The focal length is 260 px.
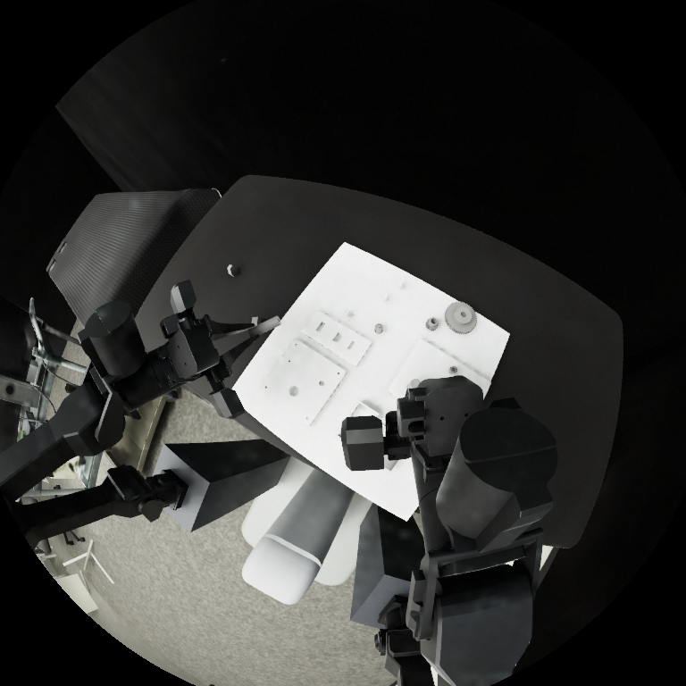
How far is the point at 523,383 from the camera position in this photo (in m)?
0.393

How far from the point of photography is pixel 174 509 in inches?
13.90

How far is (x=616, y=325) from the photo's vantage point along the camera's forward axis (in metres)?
0.395

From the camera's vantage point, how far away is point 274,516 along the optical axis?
842 millimetres

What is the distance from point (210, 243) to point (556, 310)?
0.848 meters

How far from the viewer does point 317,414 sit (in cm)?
40.2

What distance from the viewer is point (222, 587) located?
889 millimetres

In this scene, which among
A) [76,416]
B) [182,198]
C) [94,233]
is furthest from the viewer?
[94,233]

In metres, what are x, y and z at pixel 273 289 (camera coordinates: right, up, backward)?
(-0.140, 0.108, -0.500)

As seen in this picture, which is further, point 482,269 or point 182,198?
point 182,198

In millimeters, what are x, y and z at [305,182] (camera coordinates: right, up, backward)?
(-101, 439, -605)

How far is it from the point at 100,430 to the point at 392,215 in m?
0.643

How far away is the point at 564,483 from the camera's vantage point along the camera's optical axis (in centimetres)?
31.8

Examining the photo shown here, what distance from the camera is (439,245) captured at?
49.9 cm

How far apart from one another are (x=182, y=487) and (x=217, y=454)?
0.180 m

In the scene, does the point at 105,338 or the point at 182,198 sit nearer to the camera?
the point at 105,338

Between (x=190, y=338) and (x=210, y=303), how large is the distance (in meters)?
0.324

